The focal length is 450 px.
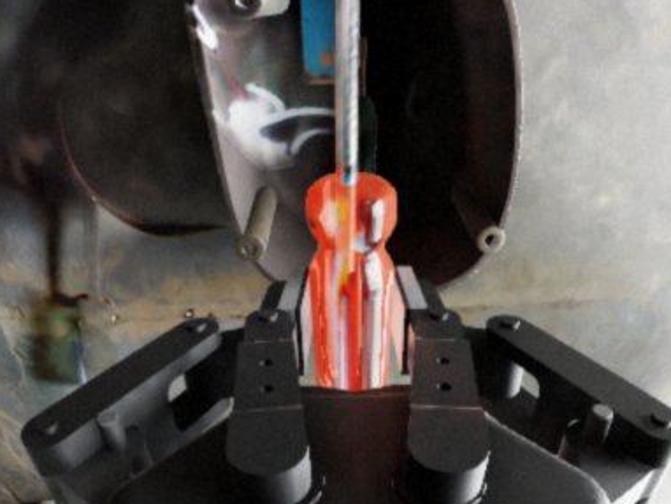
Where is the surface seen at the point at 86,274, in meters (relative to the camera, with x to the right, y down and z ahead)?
(-0.167, 0.014, 0.273)

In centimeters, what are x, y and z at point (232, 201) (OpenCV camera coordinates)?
(-4.1, -2.1, 17.9)

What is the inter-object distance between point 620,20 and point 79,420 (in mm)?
292

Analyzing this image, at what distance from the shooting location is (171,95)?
220 mm

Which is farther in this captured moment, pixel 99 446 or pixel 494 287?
pixel 494 287

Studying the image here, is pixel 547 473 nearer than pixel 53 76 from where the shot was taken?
Yes

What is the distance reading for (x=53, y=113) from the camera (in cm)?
21.9

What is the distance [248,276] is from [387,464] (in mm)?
220

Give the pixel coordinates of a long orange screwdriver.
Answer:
(345, 239)

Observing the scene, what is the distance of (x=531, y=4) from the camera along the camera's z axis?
0.20 m

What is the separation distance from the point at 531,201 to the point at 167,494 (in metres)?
0.25

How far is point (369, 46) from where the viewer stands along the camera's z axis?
0.21 metres

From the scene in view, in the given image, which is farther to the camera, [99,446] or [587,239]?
[587,239]

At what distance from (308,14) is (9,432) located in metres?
0.48

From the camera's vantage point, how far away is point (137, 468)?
0.08 metres

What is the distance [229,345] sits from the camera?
0.372 ft

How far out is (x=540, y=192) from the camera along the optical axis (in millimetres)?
252

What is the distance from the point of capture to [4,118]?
0.710 ft
